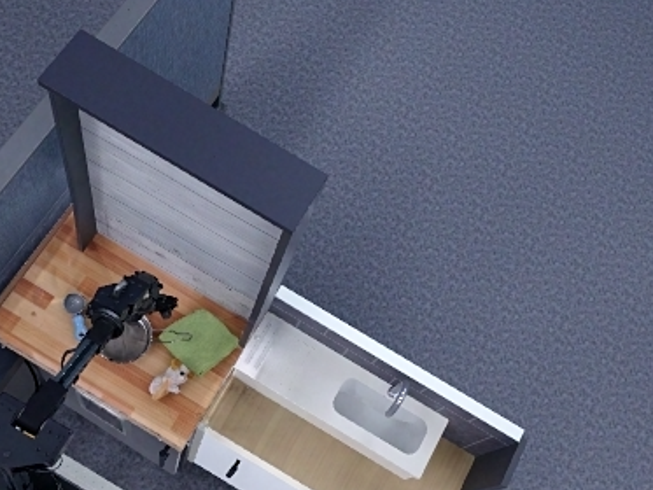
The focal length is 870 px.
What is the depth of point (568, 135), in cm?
252.2
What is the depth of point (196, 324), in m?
1.51
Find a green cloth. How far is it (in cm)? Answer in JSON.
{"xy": [210, 350], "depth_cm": 149.7}
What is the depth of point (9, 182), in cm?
131.1
